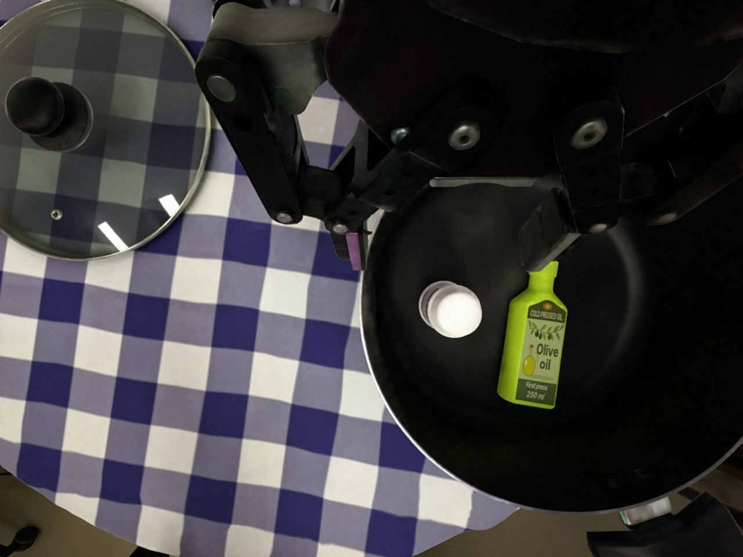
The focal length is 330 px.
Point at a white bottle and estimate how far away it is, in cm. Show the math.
Position in the image: (460, 320)
Opposite edges: (438, 332), (462, 286)
Span in pixels = sqrt((462 - 438)**2 + (332 - 286)**2) = 52 px
Actual span ~ 3.8 cm
Depth = focal length * actual span / span in pixels = 330 * 3.8 / 52 = 24.1 cm
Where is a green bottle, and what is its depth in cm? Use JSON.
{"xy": [523, 368], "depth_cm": 26.1}
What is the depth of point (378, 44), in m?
0.061
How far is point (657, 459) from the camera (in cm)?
20.6
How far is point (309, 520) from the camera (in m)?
0.305
